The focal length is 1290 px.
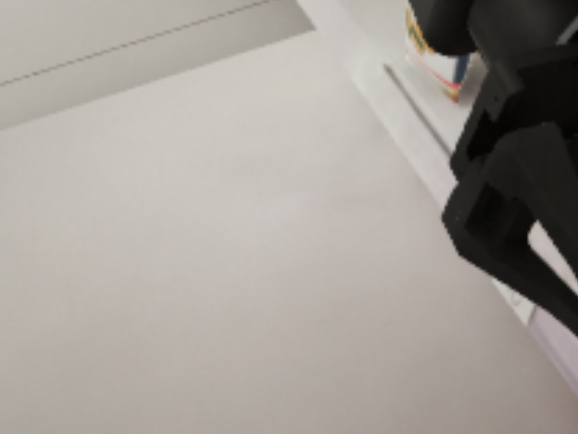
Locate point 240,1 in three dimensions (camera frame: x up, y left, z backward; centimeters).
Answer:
(28.3, 6.2, -172.5)

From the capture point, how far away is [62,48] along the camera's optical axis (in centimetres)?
172.1

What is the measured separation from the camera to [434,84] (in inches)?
46.74

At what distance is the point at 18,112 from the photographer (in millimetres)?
1603

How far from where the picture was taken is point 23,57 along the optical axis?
172.5 centimetres

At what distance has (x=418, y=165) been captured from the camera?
3.751 ft

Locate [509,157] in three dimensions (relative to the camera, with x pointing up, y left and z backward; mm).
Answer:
(19, -70, -404)

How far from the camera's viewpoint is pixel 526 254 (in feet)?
1.451

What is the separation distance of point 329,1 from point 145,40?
371 mm

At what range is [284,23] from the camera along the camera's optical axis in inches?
64.81

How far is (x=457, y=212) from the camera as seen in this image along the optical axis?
448mm

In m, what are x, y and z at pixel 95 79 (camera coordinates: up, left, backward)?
(0.169, 0.237, -1.632)

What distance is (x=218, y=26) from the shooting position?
1.679 metres
